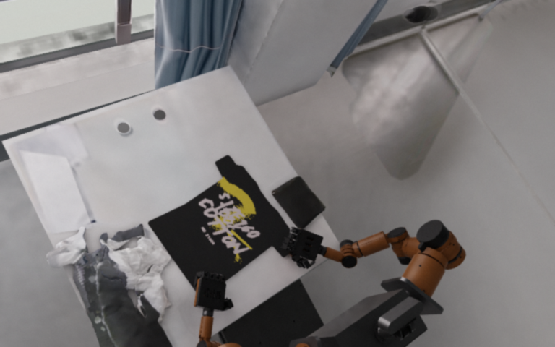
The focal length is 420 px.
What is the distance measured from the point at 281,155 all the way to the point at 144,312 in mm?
1066

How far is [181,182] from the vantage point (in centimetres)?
209.7

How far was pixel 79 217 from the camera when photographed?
1878mm

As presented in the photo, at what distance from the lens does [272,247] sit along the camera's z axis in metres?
2.129

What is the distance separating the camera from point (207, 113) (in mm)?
2296

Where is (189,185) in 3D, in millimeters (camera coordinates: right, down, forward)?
(-437, 59, 2107)

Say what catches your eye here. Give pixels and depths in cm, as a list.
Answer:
- white paper sheet (59, 185): 190.0 cm
- crumpled white cloth (61, 257): 174.8 cm

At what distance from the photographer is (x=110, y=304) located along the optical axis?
1749mm

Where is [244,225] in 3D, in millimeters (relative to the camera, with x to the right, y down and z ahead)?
(-165, 259, 2120)

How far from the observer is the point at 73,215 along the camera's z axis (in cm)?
187.2

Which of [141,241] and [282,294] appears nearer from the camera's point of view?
[141,241]

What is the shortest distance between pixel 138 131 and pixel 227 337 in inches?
45.83

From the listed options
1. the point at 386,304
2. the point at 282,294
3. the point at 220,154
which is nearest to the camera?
the point at 386,304

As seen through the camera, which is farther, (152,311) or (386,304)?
(152,311)

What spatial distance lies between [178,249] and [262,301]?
468 millimetres

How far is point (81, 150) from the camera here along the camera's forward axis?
6.541ft

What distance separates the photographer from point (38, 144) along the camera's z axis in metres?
1.937

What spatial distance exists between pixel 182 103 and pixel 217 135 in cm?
25.5
